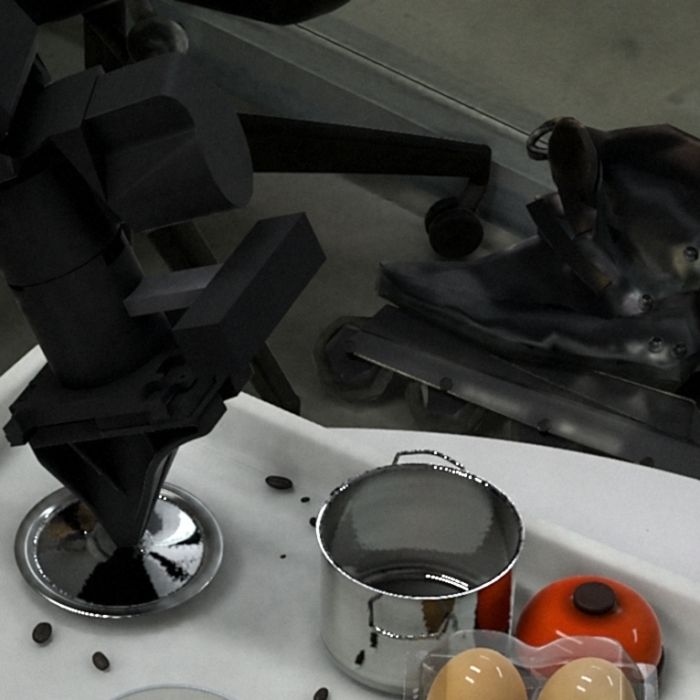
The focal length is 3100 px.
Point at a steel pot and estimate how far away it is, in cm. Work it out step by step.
Position in the image: (384, 559)
Opposite edges: (318, 618), (516, 509)
Size in pixels = sqrt((516 - 318)^2 + (618 - 509)^2) = 226 px
Real size ≈ 10.4 cm
Distance from the camera = focal length * real size / size in pixels = 3100 * 10.4 / 226 = 142.7 cm
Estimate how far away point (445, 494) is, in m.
1.45
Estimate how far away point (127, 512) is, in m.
1.46
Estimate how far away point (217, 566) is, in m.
1.47
